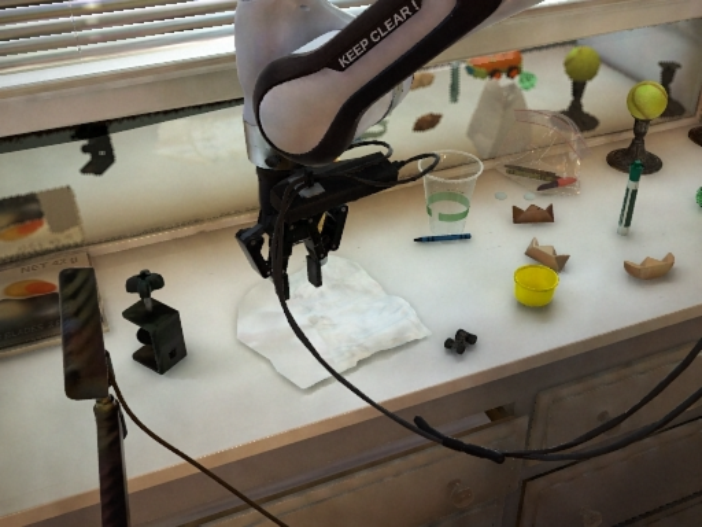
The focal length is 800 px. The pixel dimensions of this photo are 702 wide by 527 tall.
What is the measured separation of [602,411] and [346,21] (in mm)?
690

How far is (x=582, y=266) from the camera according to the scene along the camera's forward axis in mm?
1145

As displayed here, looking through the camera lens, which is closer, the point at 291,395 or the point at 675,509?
the point at 291,395

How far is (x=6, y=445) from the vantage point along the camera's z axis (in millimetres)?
883

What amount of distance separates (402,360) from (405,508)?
8.06 inches

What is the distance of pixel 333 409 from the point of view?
920 millimetres

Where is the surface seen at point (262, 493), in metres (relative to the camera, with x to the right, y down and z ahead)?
(-0.111, 0.289, 1.003)

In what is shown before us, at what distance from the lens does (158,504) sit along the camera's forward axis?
910 mm

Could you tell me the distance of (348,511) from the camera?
0.994m

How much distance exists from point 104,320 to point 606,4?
2.977 ft

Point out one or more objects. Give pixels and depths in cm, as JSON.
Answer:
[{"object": "clear plastic bag", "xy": [549, 137], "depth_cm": 127.8}, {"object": "tennis ball", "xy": [651, 96], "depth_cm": 130.3}, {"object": "plastic cup", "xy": [451, 184], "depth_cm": 114.1}, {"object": "green marker", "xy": [631, 201], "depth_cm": 117.3}, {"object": "yellow small cup", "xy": [538, 283], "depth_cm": 109.5}, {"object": "dark candle holder", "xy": [624, 159], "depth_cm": 138.1}]

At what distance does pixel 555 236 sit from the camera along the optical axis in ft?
3.972

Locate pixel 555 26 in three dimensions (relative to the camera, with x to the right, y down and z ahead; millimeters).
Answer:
(332, -383, 1292)

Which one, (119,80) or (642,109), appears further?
(642,109)

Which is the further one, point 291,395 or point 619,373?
point 619,373

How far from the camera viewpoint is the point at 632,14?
1338mm

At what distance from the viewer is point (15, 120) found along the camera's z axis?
3.432ft

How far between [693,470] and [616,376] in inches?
13.67
